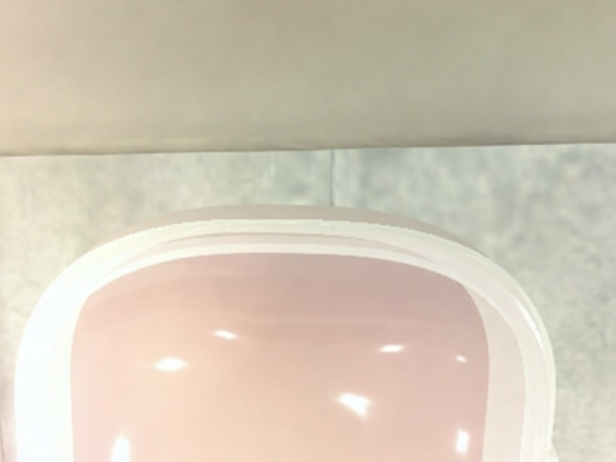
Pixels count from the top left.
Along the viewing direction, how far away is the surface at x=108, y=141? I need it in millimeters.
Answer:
182
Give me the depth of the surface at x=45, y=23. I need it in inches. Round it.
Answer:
7
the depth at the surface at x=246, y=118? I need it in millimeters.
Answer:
183
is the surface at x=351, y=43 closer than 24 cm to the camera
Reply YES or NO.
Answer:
YES
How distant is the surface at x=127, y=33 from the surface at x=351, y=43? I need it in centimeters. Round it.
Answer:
4
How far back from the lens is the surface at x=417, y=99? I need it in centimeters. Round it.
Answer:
18
